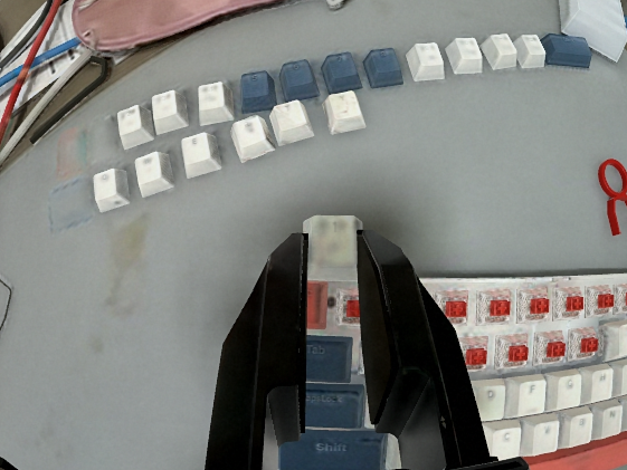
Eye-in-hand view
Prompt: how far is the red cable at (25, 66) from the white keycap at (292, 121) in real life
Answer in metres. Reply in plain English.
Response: Looks like 0.179 m.

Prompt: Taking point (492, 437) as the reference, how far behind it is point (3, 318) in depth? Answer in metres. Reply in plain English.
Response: 0.037 m farther.

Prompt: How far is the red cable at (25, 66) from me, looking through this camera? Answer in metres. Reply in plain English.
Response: Depth: 0.180 m.

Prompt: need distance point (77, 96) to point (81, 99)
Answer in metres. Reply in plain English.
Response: It comes to 0.003 m.

